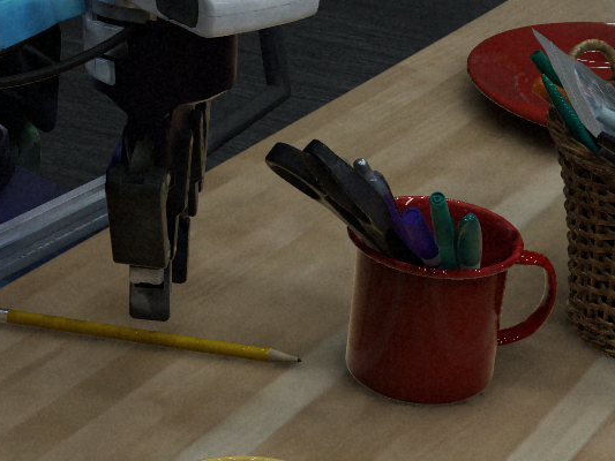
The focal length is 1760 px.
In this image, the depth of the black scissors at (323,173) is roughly 83.6 centimeters.
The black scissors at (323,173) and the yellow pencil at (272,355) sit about 14.0 centimeters from each other.
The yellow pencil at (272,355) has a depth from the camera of 93.6 centimeters.
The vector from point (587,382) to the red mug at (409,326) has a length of 12.0 centimeters.
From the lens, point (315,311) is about 99.6 centimeters away.
